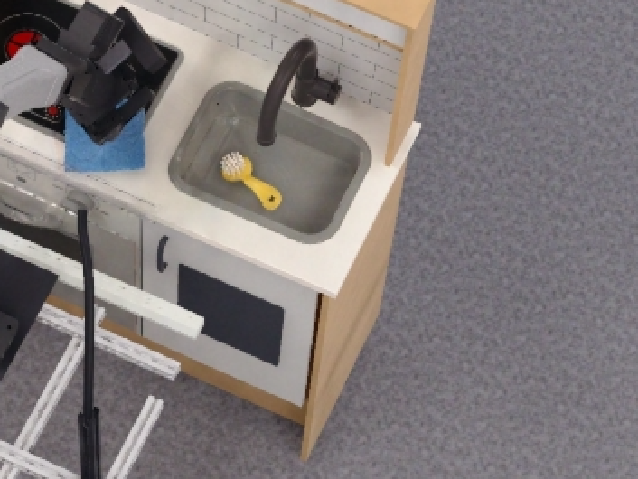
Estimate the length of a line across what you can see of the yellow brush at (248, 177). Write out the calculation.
Physical size ≈ 9.7 cm
Endpoints: (222, 158), (280, 200)
Size in pixels = √((280 − 222)² + (200 − 158)²) = 72 px
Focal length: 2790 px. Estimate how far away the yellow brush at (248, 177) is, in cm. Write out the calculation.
Distance = focal length × physical size ÷ size in pixels = 2790 × 9.7 ÷ 72 = 375.9 cm
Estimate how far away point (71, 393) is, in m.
4.262
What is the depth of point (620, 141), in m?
4.521
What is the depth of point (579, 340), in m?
4.358
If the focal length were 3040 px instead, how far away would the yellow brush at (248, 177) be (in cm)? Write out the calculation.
Distance = focal length × physical size ÷ size in pixels = 3040 × 9.7 ÷ 72 = 409.6 cm
